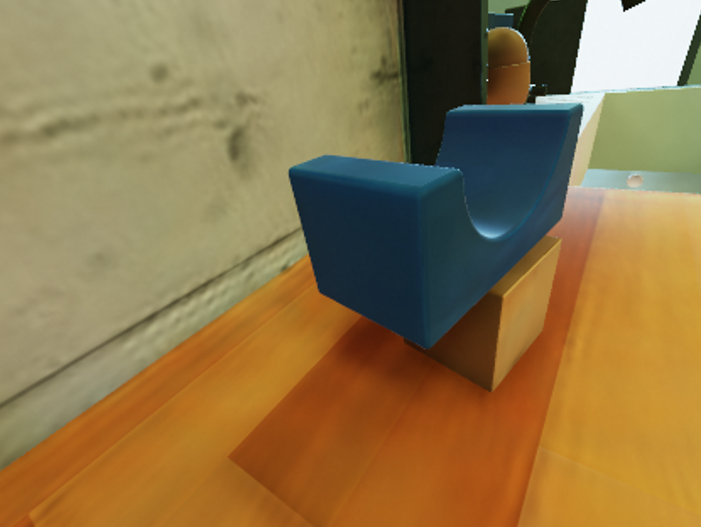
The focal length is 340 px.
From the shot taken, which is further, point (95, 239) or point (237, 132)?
point (237, 132)

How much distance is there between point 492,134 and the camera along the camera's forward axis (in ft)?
0.27

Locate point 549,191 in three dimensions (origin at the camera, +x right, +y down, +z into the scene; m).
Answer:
(0.044, -0.016, 0.074)

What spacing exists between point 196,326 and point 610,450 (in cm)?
12.3

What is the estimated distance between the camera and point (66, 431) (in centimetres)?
9.3

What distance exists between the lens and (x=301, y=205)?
0.206 feet

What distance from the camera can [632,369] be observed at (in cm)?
8.0

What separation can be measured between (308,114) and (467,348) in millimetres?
115

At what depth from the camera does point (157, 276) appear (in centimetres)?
10.8

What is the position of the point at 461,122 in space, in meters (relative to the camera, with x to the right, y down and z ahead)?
(0.028, -0.035, 0.086)

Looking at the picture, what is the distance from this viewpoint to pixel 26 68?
0.08 meters

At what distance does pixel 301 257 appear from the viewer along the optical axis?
0.519 ft

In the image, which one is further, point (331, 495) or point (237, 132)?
point (237, 132)

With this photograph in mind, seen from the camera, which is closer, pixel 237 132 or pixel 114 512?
pixel 114 512

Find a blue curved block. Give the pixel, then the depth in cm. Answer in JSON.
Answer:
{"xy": [460, 232], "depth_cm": 5.1}

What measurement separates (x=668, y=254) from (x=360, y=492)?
135 mm

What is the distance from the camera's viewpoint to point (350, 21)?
15.5 cm
